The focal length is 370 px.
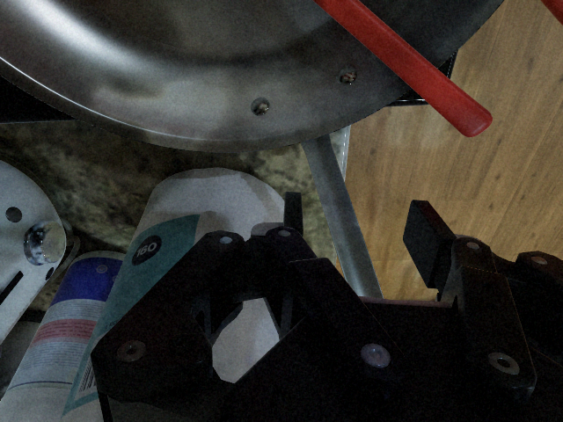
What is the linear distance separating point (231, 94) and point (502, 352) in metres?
0.204

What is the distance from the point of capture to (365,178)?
145.9 cm

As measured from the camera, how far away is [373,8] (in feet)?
0.690

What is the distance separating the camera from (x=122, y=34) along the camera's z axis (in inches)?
8.57

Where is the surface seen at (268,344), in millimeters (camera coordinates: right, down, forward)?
(-9, 94, 261)

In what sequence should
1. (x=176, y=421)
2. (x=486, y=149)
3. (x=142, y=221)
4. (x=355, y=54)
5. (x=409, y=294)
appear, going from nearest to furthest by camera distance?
(x=176, y=421) → (x=355, y=54) → (x=142, y=221) → (x=486, y=149) → (x=409, y=294)

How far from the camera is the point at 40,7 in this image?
0.659 feet

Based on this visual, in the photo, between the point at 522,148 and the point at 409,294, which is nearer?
the point at 522,148

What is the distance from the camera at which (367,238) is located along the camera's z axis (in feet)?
5.557

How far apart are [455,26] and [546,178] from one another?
1629 mm

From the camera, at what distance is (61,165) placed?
0.366 m

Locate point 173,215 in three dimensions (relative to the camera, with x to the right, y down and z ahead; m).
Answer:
(-0.094, 0.004, 0.324)

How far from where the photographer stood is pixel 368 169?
4.693 feet

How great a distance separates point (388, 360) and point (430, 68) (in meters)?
0.165

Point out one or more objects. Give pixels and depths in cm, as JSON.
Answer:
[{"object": "red spatula", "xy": [384, 41], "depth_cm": 18.3}]

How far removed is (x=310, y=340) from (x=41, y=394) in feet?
1.129

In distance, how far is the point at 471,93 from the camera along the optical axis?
1234mm

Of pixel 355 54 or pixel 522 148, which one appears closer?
pixel 355 54
